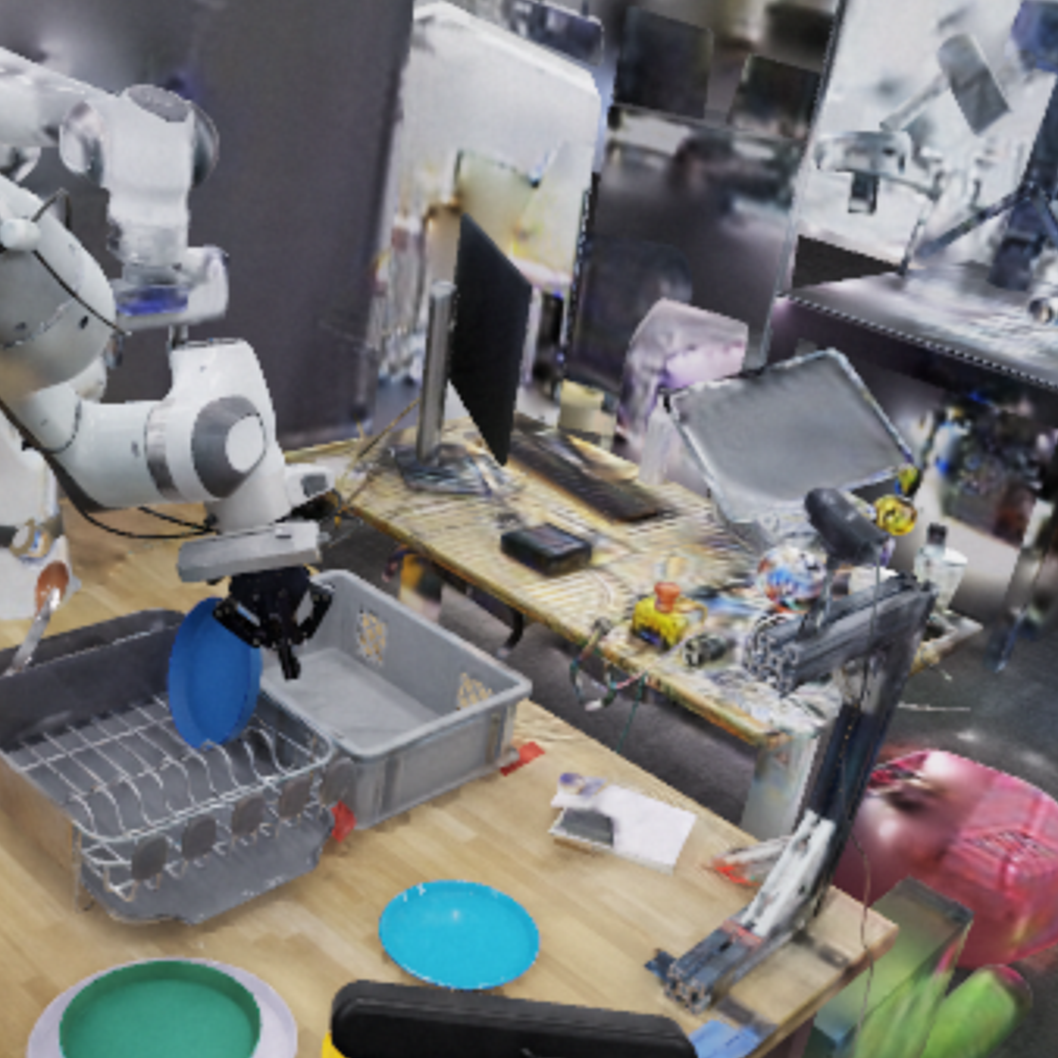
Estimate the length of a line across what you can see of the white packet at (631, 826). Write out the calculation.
Actual size ≈ 17.0 cm
Edges: (551, 804), (682, 841)
Apparent size = √((682 − 551)² + (841 − 804)²) = 136 px
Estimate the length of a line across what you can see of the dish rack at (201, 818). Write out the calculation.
Actual size ≈ 36.1 cm
Edges: (0, 809), (334, 806)
Apparent size = √((334 − 0)² + (809 − 806)²) = 334 px
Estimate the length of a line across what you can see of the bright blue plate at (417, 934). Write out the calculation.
Actual size ≈ 17.5 cm
Edges: (379, 934), (537, 934)
Apparent size = 537 − 379 = 158 px
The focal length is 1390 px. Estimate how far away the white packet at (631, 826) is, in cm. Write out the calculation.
Depth = focal length × actual size ÷ apparent size = 1390 × 17.0 ÷ 136 = 173.8 cm
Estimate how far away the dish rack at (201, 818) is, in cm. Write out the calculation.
Depth = focal length × actual size ÷ apparent size = 1390 × 36.1 ÷ 334 = 150.2 cm
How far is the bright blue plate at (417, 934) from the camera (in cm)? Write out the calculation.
Depth = focal length × actual size ÷ apparent size = 1390 × 17.5 ÷ 158 = 154.0 cm
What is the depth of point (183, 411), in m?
1.23
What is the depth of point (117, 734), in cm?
171.7
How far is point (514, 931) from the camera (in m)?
1.55
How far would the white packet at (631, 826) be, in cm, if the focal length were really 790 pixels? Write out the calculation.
Depth = focal length × actual size ÷ apparent size = 790 × 17.0 ÷ 136 = 98.8 cm
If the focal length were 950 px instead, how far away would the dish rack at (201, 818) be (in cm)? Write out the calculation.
Depth = focal length × actual size ÷ apparent size = 950 × 36.1 ÷ 334 = 102.7 cm
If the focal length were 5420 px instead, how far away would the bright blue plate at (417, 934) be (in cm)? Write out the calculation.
Depth = focal length × actual size ÷ apparent size = 5420 × 17.5 ÷ 158 = 600.3 cm
